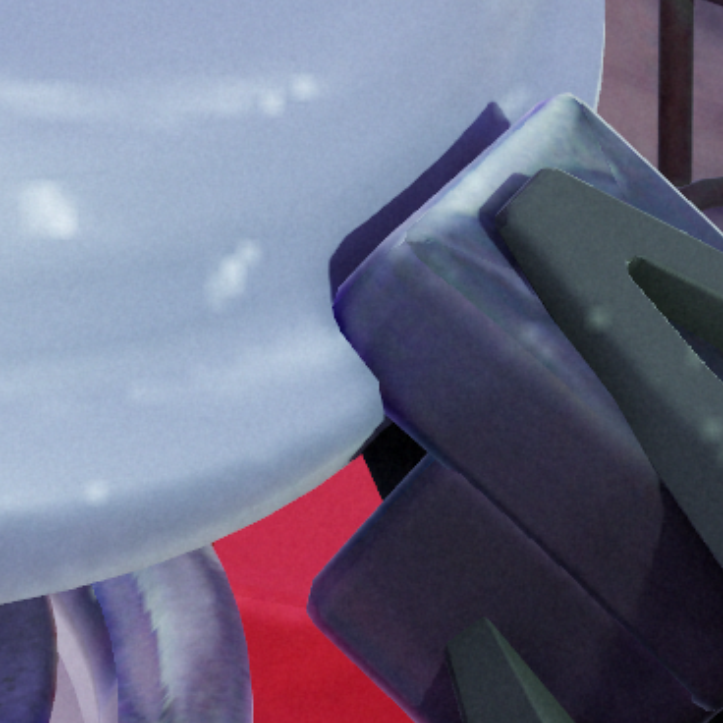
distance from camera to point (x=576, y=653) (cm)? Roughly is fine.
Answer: 49
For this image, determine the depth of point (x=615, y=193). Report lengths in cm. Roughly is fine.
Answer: 51
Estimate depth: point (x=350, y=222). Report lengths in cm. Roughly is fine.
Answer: 49
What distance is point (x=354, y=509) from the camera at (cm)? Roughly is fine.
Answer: 197
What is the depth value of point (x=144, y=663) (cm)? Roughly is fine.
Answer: 64
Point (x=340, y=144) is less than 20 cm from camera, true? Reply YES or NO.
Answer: NO
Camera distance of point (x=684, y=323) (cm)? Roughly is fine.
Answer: 49
